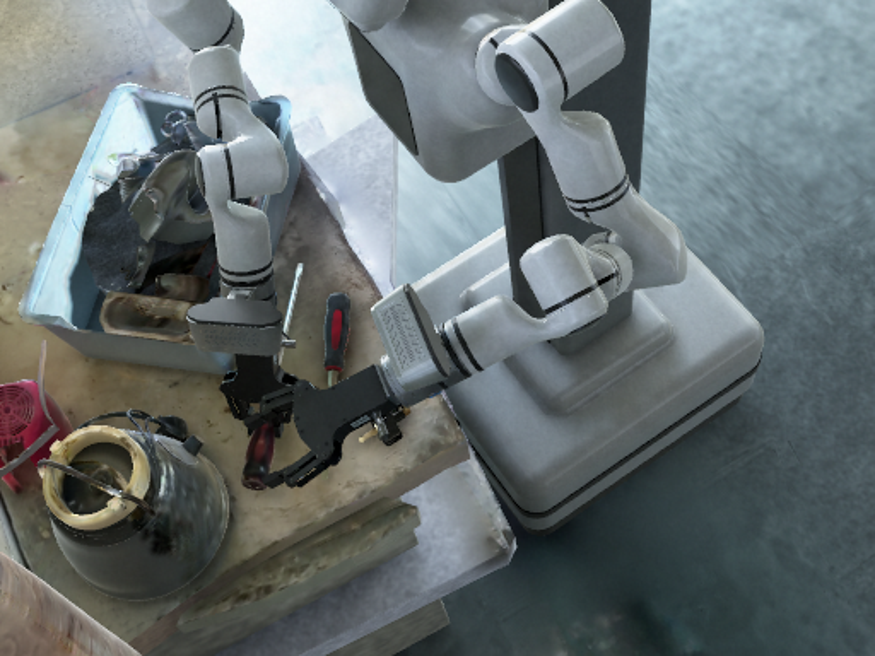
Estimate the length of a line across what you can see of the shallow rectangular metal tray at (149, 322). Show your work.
Actual size ~ 5.5 cm
Opposite edges: (148, 339), (153, 295)
Size in pixels = sqrt((153 - 148)**2 + (339 - 295)**2) = 44 px
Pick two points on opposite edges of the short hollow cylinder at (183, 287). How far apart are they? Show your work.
Actual size ~ 6.1 cm
Opposite edges: (155, 285), (208, 289)
Size in pixels = sqrt((208 - 155)**2 + (289 - 285)**2) = 53 px
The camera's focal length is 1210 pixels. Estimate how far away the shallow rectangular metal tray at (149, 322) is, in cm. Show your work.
Distance from the camera = focal length * actual size / size in pixels = 1210 * 5.5 / 44 = 151.2 cm
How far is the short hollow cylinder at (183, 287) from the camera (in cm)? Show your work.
Distance from the camera = focal length * actual size / size in pixels = 1210 * 6.1 / 53 = 139.3 cm
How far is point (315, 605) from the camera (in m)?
1.84
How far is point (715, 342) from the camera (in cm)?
216.4
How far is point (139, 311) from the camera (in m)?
1.44
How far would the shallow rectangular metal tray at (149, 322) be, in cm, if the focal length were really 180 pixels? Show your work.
Distance from the camera = focal length * actual size / size in pixels = 180 * 5.5 / 44 = 22.5 cm
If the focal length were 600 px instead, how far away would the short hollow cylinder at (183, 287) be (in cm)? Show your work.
Distance from the camera = focal length * actual size / size in pixels = 600 * 6.1 / 53 = 69.1 cm
